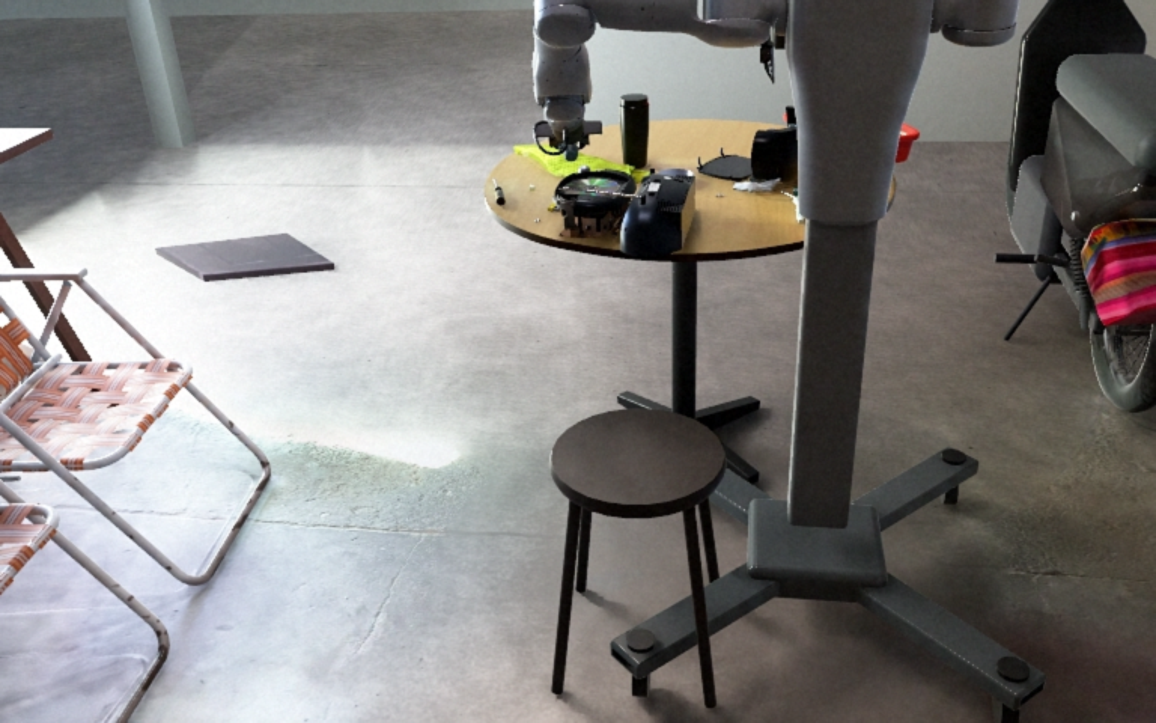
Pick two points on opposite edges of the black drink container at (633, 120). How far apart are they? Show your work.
Real size ~ 17.3 cm
Edge pixels: (633, 93), (633, 167)
Size in the image = 167 - 93 = 74 px
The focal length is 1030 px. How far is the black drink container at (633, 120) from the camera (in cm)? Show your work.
Depth = focal length * real size / size in the image = 1030 * 17.3 / 74 = 240.8 cm
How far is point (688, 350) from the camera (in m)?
2.65
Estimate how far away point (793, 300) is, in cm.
354.5
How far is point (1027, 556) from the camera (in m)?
2.33
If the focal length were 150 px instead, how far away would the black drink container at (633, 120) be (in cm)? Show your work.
Depth = focal length * real size / size in the image = 150 * 17.3 / 74 = 35.1 cm
